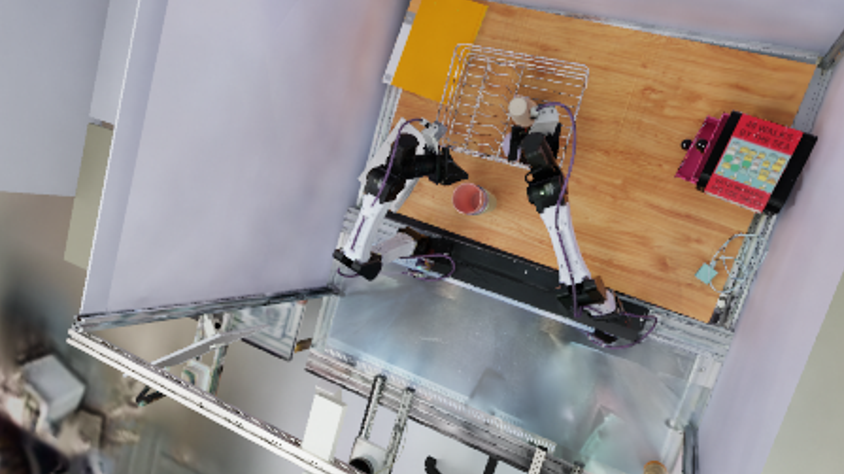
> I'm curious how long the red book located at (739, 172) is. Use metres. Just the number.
0.20
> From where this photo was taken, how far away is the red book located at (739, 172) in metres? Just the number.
1.48
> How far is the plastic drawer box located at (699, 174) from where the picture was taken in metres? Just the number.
1.58
